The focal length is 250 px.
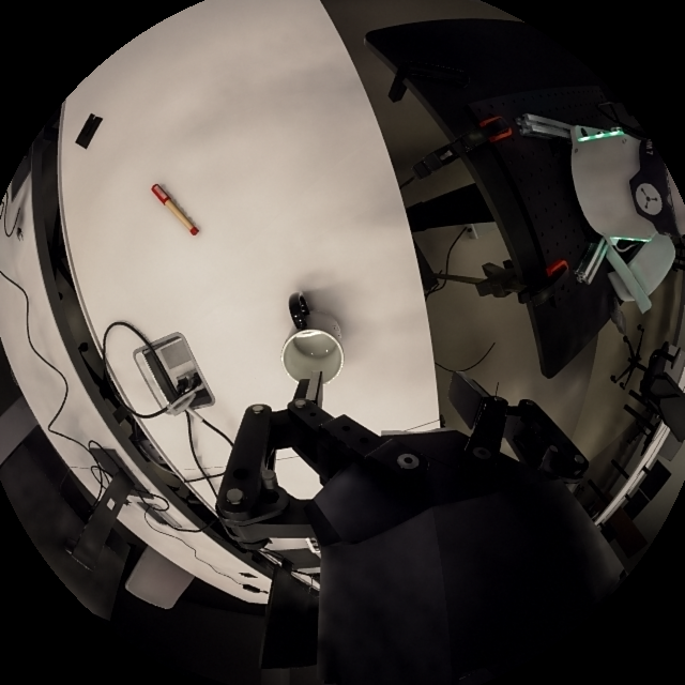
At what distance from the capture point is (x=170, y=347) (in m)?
0.443

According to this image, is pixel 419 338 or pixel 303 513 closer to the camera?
pixel 303 513

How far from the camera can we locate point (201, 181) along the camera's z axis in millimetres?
307

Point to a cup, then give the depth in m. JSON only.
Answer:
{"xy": [320, 353], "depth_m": 0.419}

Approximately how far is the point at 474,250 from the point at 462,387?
3.937 feet

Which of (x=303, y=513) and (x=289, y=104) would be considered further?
(x=289, y=104)

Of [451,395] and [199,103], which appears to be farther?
[199,103]

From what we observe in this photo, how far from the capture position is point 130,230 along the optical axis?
12.50 inches

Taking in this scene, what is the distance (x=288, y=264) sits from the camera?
1.213 ft

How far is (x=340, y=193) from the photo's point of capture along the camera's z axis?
1.098 ft

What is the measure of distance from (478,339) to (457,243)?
0.532 meters

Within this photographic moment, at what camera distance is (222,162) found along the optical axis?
0.299 meters

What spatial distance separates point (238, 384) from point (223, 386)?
0.033 meters

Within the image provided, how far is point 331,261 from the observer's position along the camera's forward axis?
1.222 ft

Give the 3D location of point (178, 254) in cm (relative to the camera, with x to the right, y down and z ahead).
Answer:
(-27.5, -14.8, 34.6)

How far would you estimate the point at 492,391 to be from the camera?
54.65 inches

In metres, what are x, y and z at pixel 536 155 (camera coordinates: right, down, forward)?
(0.256, -0.246, 0.199)

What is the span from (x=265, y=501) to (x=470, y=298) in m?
1.316
